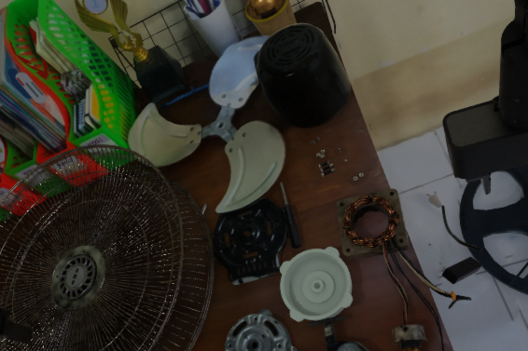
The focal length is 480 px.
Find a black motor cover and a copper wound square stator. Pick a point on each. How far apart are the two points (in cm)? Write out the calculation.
Black motor cover: pixel (293, 76), depth ≈ 77.3 cm
Copper wound square stator: pixel (351, 245), depth ≈ 72.3 cm
Difference across the image ≈ 28.1 cm
Depth difference = 77.3 − 72.3 = 5.0 cm
Total distance = √(difference across the image² + depth difference²) = √(28.1² + 5.0²) = 28.5 cm
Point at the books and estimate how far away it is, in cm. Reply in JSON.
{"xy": [6, 84], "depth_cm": 83.5}
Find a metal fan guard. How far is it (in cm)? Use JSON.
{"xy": [74, 250], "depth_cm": 89.0}
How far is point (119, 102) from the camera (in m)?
1.03
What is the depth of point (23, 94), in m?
0.87
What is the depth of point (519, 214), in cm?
132.7
